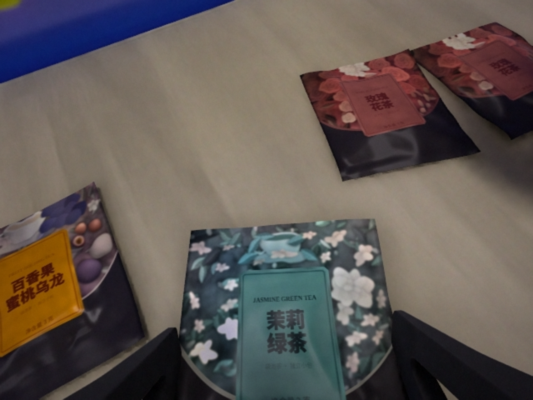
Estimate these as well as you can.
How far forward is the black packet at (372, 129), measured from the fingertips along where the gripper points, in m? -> About 0.098 meters.
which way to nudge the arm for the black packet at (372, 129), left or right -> Right.
